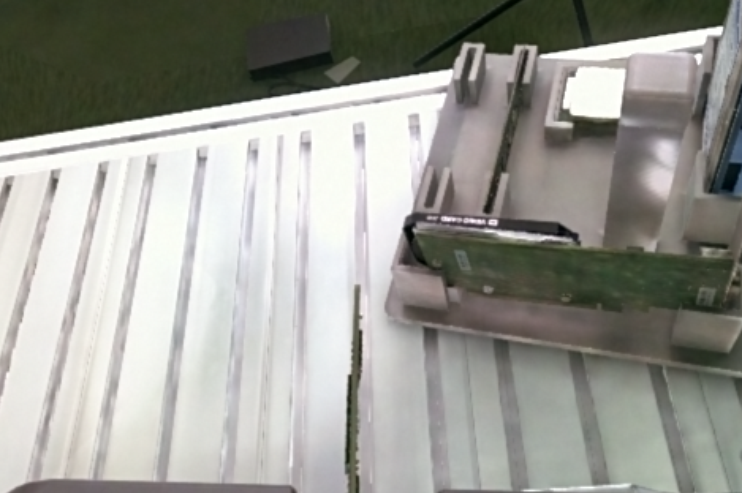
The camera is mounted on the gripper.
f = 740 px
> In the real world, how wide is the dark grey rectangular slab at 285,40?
about 21 cm
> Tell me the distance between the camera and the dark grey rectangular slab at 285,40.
about 181 cm
